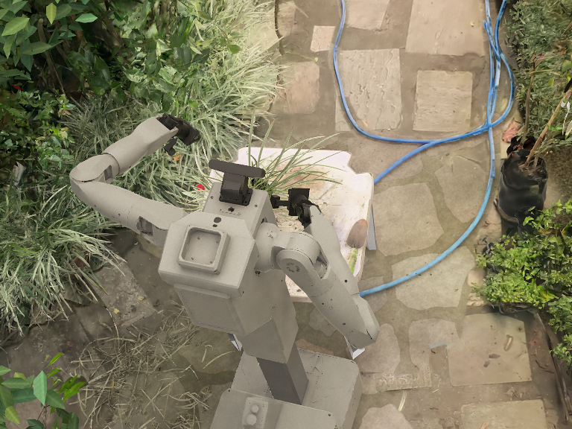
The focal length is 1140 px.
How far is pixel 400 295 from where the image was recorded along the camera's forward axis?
5106 millimetres

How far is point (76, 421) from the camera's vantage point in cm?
424.9

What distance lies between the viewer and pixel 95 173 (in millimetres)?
3877

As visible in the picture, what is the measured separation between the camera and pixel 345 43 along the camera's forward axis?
5887 millimetres

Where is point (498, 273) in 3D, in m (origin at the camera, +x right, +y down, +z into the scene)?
(0.930, 0.259, 4.998)

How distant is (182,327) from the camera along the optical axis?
5187 millimetres

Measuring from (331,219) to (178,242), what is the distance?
1.25 m

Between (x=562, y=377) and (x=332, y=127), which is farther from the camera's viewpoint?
(x=332, y=127)

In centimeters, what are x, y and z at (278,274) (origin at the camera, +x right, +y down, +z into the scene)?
(-2.6, 20.2, 384.4)

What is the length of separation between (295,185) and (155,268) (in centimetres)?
102.4

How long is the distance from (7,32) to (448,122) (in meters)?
2.17

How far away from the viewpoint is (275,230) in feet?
11.68

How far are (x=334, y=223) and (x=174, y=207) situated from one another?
1.03 metres

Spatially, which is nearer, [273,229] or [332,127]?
[273,229]

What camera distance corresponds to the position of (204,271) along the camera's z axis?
10.998 feet

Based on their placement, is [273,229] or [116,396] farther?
[116,396]

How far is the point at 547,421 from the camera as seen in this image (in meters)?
4.71

